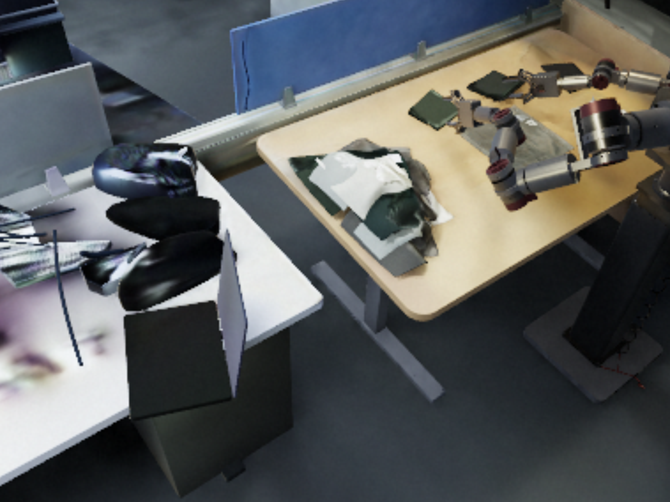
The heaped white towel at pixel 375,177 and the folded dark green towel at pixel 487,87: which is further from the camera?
folded dark green towel

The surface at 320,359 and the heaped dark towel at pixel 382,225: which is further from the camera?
surface at 320,359

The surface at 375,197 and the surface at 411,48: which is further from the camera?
surface at 411,48

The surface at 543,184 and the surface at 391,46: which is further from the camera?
surface at 391,46

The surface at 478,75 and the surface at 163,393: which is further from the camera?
surface at 478,75

